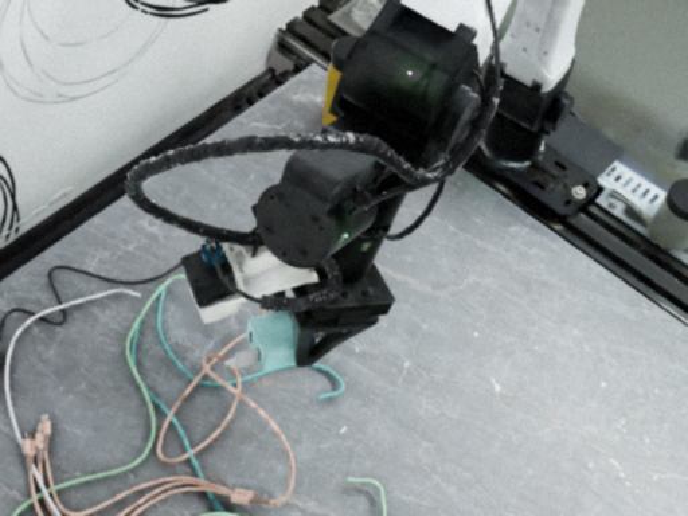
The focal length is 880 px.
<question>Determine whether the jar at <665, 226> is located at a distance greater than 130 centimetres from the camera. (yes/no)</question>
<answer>No</answer>
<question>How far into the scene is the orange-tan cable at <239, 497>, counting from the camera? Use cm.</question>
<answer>72.1 centimetres</answer>
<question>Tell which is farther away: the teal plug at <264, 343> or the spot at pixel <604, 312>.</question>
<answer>The spot at pixel <604, 312></answer>
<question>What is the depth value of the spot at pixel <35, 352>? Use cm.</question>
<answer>80.2 centimetres</answer>
